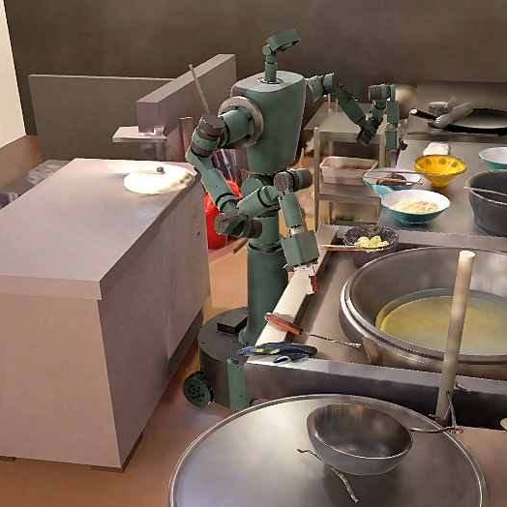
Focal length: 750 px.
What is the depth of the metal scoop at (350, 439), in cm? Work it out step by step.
Real size ≈ 21.4 cm
Edge pixels: (309, 439), (412, 439)
Size in the image = 412 - 309 = 103 px
Depth = focal length × real size / size in the image = 750 × 21.4 / 103 = 155.8 cm
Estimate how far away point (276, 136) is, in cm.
254.8
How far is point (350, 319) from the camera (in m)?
2.040
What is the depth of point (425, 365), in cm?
185.1
